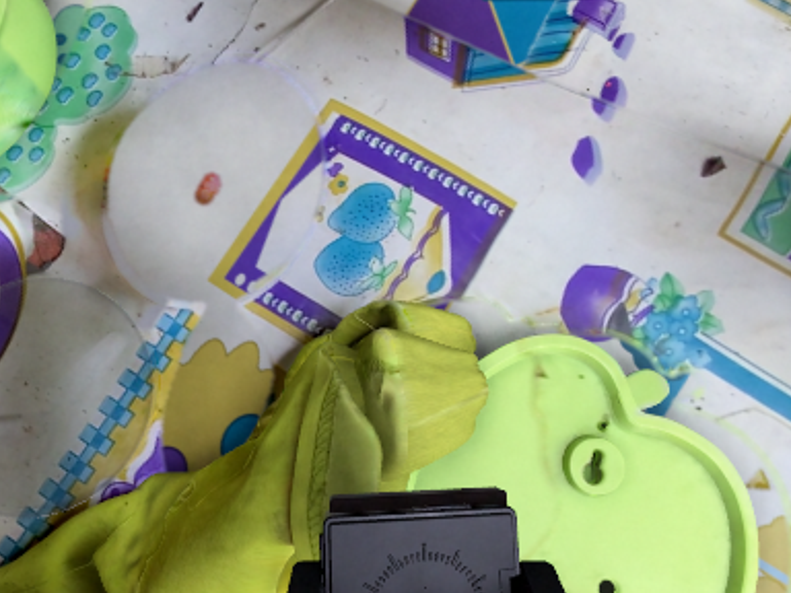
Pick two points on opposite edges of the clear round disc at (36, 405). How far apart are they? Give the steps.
Actual size ≈ 12.2 cm
Endpoints: (36, 277), (36, 516)
Size in the image = 516 - 277 = 239 px
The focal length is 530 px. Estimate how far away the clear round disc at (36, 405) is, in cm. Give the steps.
Depth = focal length × actual size / size in the image = 530 × 12.2 / 239 = 27.1 cm
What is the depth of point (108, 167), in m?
0.287
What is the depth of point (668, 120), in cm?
27.1
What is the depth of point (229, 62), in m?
0.293
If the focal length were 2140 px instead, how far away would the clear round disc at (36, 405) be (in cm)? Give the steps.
Depth = focal length × actual size / size in the image = 2140 × 12.2 / 239 = 109.2 cm
